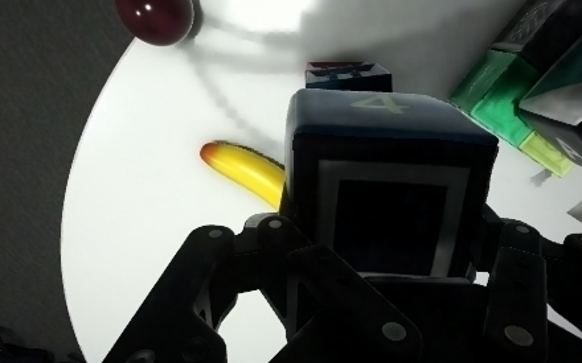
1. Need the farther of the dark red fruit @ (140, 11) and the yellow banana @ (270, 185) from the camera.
the yellow banana
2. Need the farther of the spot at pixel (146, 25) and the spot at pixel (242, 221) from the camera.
the spot at pixel (242, 221)
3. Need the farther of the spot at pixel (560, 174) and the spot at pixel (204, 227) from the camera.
the spot at pixel (560, 174)
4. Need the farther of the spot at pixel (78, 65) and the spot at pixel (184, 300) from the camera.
the spot at pixel (78, 65)
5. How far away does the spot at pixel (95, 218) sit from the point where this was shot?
40.1 cm
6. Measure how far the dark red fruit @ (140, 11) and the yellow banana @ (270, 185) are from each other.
16.8 cm
